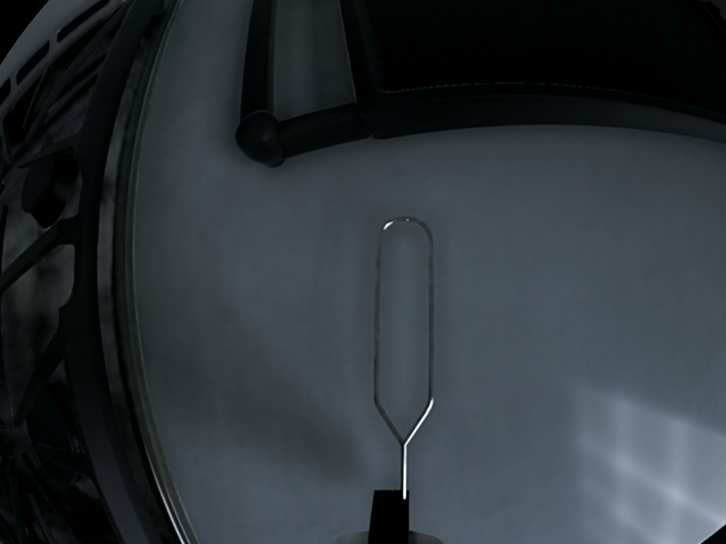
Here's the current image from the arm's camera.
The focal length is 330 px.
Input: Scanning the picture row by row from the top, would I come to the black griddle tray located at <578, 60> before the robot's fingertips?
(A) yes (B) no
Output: A
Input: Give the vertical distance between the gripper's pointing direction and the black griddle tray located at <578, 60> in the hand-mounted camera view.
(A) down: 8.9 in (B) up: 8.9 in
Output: B
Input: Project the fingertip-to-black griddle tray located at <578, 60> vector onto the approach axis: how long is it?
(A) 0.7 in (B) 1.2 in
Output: B
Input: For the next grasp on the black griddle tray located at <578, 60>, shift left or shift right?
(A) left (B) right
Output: B
